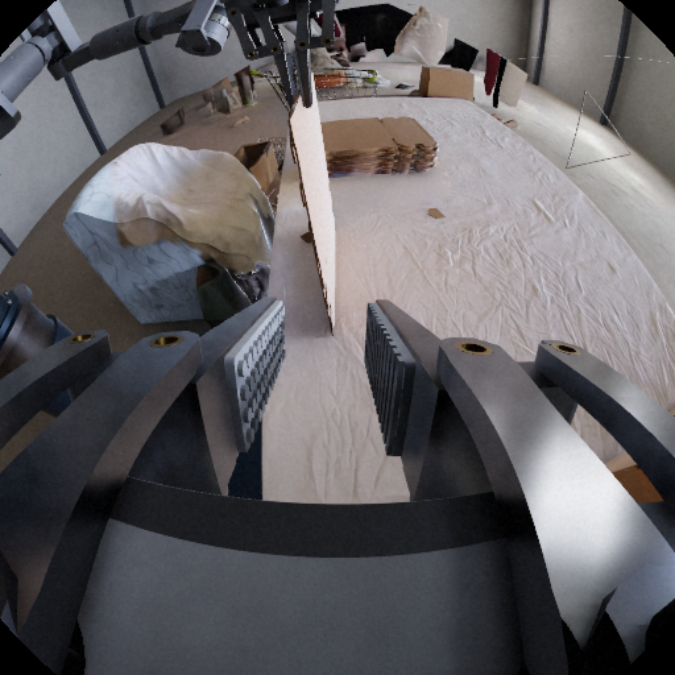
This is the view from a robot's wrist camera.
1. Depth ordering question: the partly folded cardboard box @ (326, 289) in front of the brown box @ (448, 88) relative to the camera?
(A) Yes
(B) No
(A)
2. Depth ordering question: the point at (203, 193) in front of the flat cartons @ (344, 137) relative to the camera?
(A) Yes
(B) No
(B)
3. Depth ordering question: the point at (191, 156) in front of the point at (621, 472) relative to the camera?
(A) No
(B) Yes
(A)
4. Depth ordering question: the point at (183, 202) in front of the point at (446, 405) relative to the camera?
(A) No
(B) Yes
(A)
